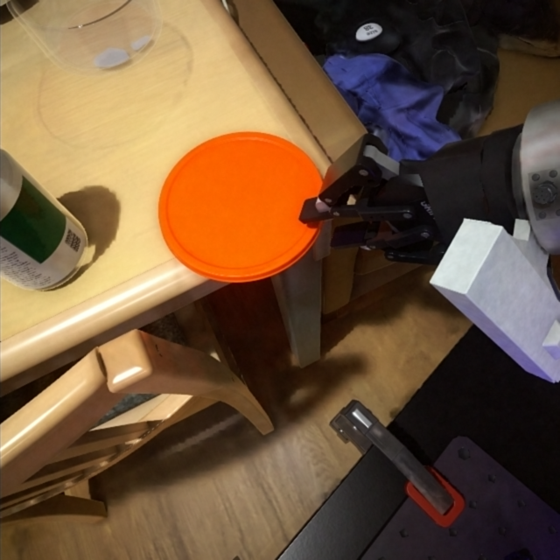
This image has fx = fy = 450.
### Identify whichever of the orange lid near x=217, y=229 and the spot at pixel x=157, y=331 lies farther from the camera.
spot at pixel x=157, y=331

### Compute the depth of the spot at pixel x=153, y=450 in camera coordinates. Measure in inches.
43.1

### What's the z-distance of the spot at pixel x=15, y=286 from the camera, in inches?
16.2

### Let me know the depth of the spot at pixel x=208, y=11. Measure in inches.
20.7

